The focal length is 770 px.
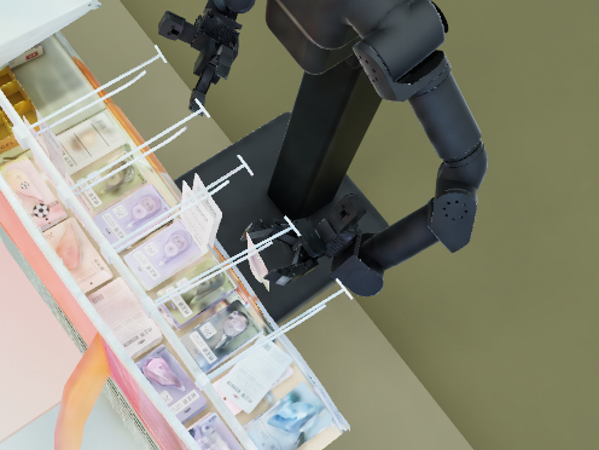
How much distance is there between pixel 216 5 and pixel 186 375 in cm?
85.4

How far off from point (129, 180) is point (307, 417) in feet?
2.13

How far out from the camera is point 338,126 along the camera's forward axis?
1.97m

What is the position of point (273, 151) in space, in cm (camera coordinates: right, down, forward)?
(-8.7, -24.0, 261.1)

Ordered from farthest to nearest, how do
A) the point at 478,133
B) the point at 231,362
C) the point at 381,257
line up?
1. the point at 381,257
2. the point at 478,133
3. the point at 231,362

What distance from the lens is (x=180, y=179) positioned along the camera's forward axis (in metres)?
2.51

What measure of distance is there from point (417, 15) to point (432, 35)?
0.134ft

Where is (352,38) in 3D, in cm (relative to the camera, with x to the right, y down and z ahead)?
(9.4, -33.1, 142.2)

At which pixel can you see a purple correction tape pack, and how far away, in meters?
(158, 248), 1.639 meters

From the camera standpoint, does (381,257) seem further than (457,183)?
Yes

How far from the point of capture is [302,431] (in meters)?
1.54

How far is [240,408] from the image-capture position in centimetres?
156.1

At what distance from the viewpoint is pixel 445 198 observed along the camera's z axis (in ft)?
4.57

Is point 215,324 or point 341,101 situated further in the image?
point 341,101

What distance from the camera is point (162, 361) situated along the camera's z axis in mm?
1522

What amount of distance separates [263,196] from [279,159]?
0.25 meters

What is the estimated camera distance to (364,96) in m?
1.91

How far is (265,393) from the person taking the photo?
156.7 cm

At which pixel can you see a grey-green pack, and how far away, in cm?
(220, 339), 156.8 cm

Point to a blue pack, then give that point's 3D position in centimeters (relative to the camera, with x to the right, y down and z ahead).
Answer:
(278,423), at (-4.3, 40.3, 153.4)
